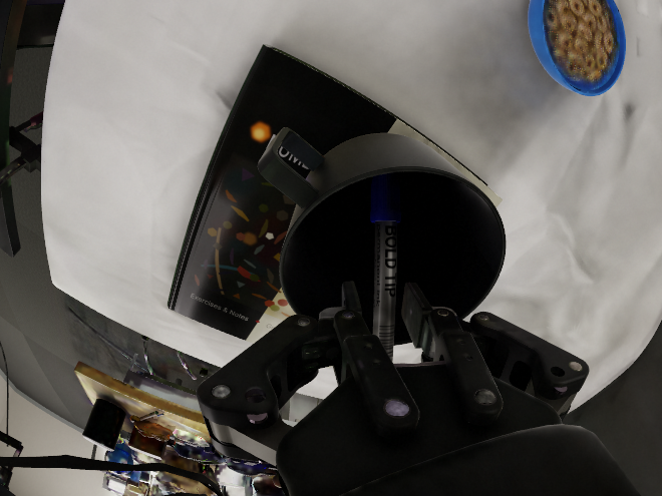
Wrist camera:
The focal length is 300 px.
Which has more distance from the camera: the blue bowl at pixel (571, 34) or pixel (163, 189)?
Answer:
pixel (163, 189)
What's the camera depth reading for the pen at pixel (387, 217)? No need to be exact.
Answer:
0.18 meters
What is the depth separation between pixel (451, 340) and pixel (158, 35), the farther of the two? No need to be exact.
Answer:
0.07 meters
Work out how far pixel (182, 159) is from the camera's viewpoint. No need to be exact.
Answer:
0.22 meters
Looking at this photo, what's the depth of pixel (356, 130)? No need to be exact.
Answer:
0.19 meters
